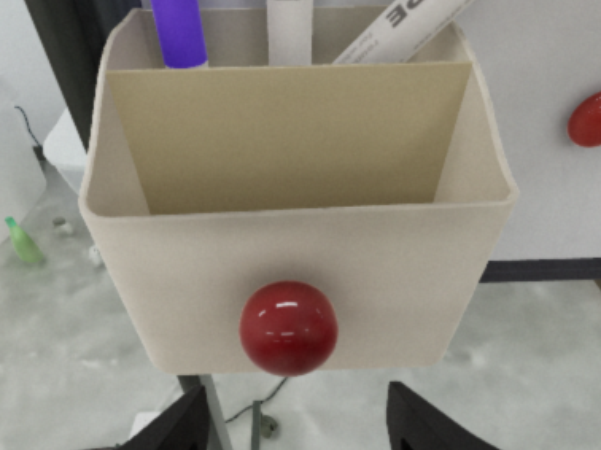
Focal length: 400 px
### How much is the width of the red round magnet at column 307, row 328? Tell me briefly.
Somewhere near 2.9 cm.

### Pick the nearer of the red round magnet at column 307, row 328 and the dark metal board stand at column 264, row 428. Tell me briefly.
The red round magnet is closer.

